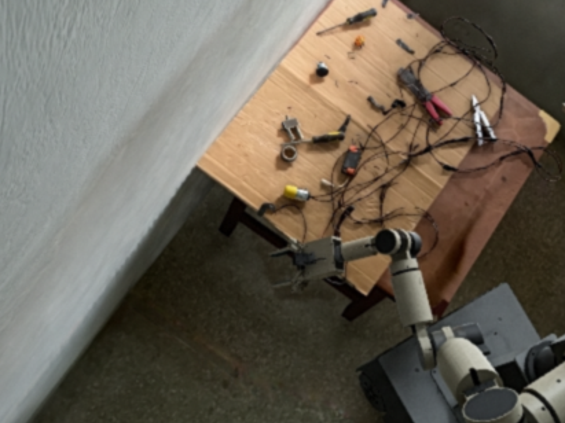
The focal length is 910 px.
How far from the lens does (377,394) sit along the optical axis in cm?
273.6

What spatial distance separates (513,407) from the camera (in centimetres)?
160.9

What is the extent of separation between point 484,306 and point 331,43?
0.916m

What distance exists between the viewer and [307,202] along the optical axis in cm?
230.1

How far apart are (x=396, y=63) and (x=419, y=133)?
0.207 metres

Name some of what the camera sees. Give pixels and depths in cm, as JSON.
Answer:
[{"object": "red handled wire stripper", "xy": [410, 83], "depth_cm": 245.6}]

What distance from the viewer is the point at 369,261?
228.7 cm

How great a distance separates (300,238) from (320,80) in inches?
17.30

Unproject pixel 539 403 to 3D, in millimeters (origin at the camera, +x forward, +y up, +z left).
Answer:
(1659, -360, -482)

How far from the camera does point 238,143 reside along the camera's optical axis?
2312 mm

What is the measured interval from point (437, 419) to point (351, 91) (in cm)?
96.9

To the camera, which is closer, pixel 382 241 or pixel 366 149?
pixel 382 241

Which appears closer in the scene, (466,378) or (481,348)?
(466,378)

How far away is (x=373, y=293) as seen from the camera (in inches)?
102.79

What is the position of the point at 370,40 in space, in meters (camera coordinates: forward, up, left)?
(2.479, 0.464, -0.239)

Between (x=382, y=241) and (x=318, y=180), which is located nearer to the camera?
(x=382, y=241)

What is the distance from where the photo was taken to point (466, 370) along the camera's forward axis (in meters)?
1.726

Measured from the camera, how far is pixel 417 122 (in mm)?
2433
